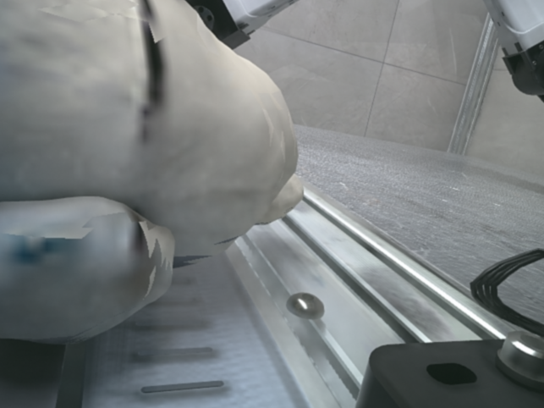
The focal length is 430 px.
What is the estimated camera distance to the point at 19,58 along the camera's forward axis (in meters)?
0.07

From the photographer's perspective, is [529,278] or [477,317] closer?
[477,317]

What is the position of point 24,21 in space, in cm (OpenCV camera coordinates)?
(-3.8, -2.8, 6.6)

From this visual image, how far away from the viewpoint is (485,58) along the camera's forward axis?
3.391 feet

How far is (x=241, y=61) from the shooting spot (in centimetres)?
11.0

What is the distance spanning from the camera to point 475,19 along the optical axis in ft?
3.37

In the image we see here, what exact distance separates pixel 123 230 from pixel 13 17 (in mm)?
36

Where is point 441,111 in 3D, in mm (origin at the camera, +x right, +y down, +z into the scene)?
(440, -241, 1077)

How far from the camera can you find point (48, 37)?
2.64 inches

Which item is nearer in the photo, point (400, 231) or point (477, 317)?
point (477, 317)

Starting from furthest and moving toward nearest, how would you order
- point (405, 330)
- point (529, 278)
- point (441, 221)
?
point (441, 221) → point (529, 278) → point (405, 330)

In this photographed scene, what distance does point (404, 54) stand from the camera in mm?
993

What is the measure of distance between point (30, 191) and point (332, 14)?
948 mm

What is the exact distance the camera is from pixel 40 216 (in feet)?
0.22

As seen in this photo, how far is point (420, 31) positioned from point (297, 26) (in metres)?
0.32

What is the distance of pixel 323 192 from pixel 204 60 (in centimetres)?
20.1

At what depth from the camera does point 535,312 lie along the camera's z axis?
15.5 cm
